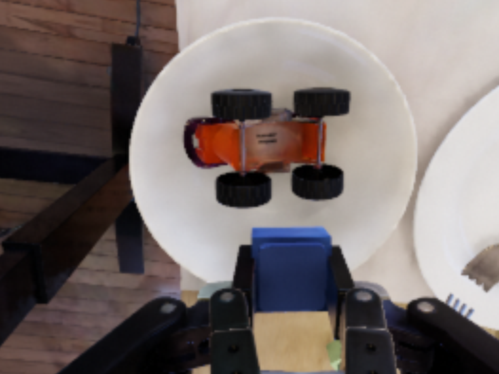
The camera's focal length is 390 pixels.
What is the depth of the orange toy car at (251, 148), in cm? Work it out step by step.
Actual span ≈ 7.2 cm
Endpoints: (185, 150), (324, 147)
Span in the image = sqrt((324 - 185)^2 + (150 - 147)^2) = 139 px
Depth = focal length * actual span / span in the image = 390 * 7.2 / 139 = 20.2 cm
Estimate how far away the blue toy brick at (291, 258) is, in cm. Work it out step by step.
Actual span ≈ 3.3 cm
Endpoints: (290, 228), (293, 311)
Span in the image = sqrt((293 - 290)^2 + (311 - 228)^2) = 83 px
Depth = focal length * actual span / span in the image = 390 * 3.3 / 83 = 15.5 cm
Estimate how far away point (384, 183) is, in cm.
21.1
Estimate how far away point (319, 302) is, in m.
0.157
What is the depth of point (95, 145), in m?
1.127
